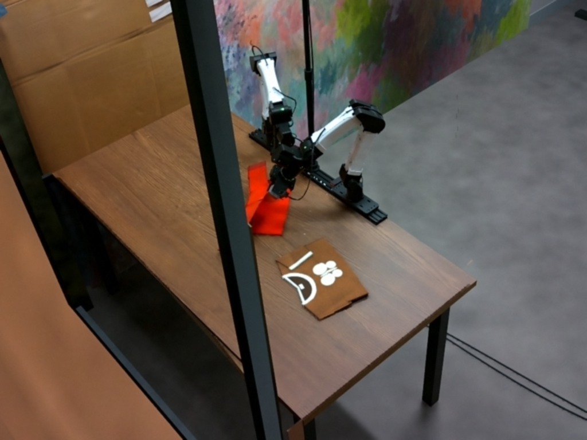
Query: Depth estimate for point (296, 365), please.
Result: 2.27 metres
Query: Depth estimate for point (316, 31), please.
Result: 3.74 metres
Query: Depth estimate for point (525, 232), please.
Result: 3.67 metres
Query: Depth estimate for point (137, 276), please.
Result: 3.63 metres
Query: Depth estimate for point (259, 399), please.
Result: 1.84 metres
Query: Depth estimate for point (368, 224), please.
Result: 2.71 metres
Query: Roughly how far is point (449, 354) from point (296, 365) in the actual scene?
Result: 1.13 metres
